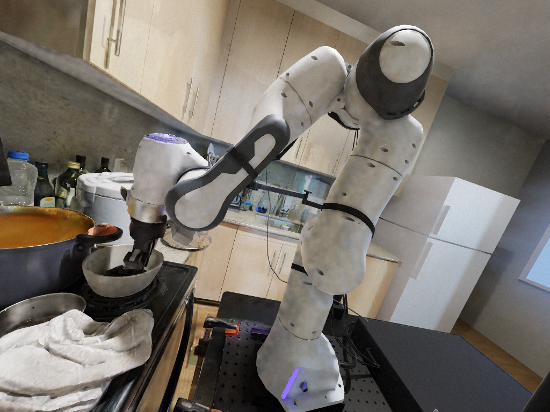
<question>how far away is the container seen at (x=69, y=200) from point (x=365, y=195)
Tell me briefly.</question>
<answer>My estimate is 90 cm.</answer>
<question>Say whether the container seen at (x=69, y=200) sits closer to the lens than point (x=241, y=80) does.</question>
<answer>Yep</answer>
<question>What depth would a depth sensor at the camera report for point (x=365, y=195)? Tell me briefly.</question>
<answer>I'd estimate 32 cm.</answer>
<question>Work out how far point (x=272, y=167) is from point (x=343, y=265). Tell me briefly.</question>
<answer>179 cm or so.</answer>
